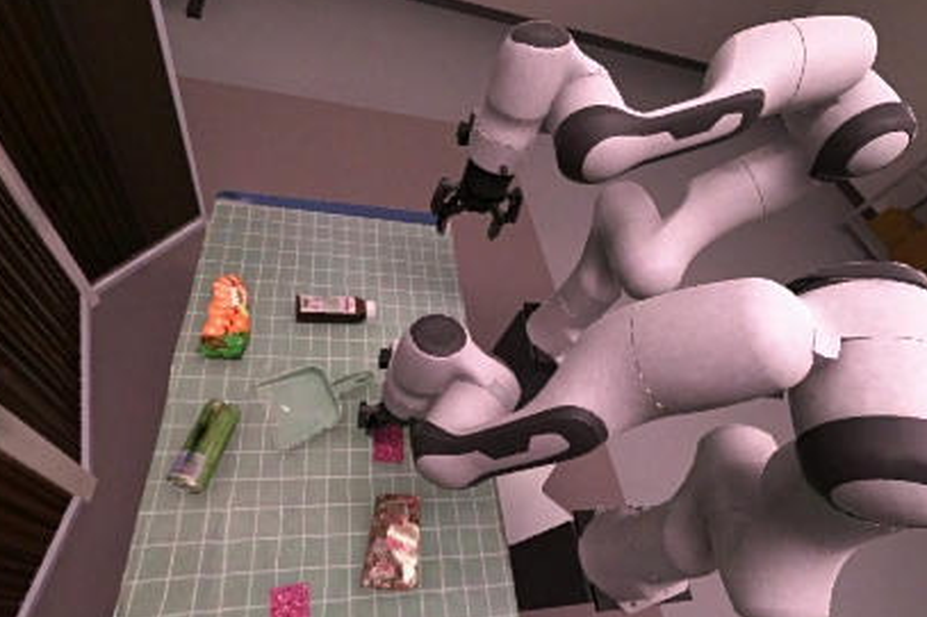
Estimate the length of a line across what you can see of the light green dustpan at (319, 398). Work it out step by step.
Physical span: about 20.5 cm
Edges: (266, 417), (373, 379)
Span in the image = sqrt((373 - 266)^2 + (417 - 379)^2) = 114 px
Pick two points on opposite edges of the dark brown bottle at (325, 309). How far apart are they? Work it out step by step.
Physical span: about 14.1 cm
Edges: (296, 308), (366, 311)
Span in the image = sqrt((366 - 296)^2 + (311 - 308)^2) = 70 px
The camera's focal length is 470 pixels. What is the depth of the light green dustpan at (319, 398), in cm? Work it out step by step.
Depth = focal length * physical span / span in the image = 470 * 20.5 / 114 = 84.5 cm
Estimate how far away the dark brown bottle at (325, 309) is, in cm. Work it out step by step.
Depth = focal length * physical span / span in the image = 470 * 14.1 / 70 = 94.7 cm
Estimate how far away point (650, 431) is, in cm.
194.6
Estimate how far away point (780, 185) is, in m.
0.73
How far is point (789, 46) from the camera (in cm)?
56.7
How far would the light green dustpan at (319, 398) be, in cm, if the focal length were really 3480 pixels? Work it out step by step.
Depth = focal length * physical span / span in the image = 3480 * 20.5 / 114 = 625.8 cm
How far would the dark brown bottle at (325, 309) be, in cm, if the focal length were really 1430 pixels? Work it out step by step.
Depth = focal length * physical span / span in the image = 1430 * 14.1 / 70 = 288.0 cm
